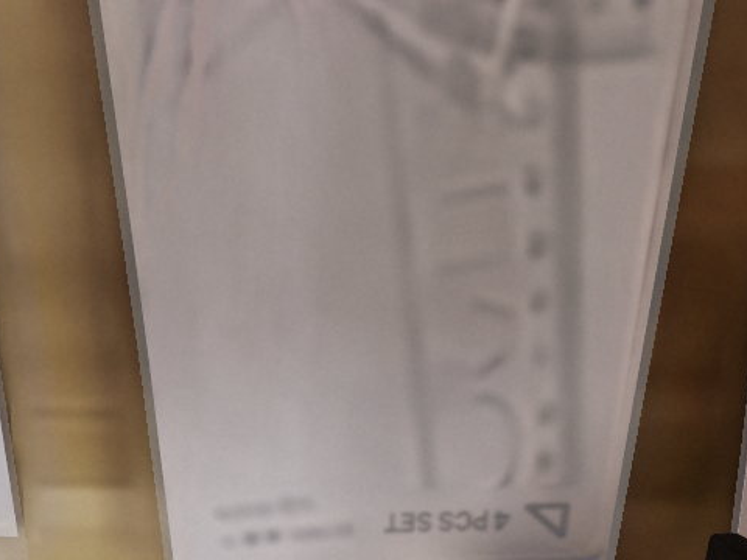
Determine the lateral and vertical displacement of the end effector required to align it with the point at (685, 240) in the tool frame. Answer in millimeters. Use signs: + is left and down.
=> [-55, -22]
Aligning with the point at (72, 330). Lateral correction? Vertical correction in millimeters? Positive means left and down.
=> [+40, -6]
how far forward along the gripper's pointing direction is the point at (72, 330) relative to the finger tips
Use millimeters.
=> 49
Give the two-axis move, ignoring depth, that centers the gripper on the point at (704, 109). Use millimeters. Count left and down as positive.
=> [-54, -43]
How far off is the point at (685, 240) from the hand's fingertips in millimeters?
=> 76
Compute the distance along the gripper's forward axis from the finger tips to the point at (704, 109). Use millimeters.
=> 47
